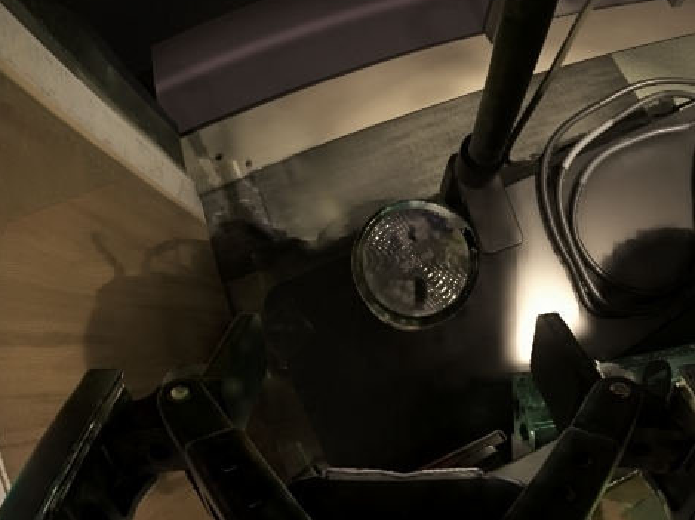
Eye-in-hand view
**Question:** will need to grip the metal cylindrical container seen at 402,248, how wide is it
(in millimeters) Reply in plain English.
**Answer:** The true width of the metal cylindrical container seen at 402,248 is 59mm.

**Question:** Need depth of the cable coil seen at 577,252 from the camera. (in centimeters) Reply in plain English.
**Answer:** The cable coil seen at 577,252 lies at roughly 26.1cm from the camera.

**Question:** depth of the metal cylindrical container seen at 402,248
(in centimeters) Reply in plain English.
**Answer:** The distance from the camera to the metal cylindrical container seen at 402,248 is 20.6cm.

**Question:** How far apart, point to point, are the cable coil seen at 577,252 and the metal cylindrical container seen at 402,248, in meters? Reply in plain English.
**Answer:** Between the cable coil seen at 577,252 and the metal cylindrical container seen at 402,248, the distance is 0.125m.

